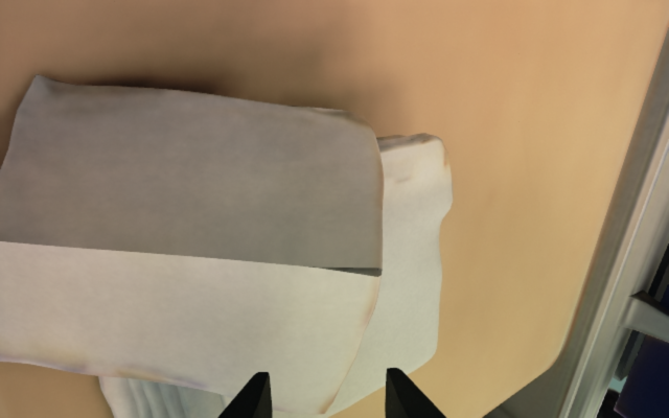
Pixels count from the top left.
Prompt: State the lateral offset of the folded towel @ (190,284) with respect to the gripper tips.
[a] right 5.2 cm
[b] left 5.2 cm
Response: b

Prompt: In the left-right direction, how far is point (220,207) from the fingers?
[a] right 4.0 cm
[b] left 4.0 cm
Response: b

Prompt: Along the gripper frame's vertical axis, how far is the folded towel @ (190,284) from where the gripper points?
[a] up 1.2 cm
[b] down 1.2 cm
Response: b

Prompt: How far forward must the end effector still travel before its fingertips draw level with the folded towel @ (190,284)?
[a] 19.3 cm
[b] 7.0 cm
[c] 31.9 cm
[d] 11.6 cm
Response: b

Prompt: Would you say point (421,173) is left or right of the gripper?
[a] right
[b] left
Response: a

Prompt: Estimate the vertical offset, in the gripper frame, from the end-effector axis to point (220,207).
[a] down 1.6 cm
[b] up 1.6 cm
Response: b

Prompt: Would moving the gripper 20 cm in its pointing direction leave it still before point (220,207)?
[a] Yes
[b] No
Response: b

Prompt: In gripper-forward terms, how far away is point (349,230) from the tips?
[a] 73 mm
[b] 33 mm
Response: a

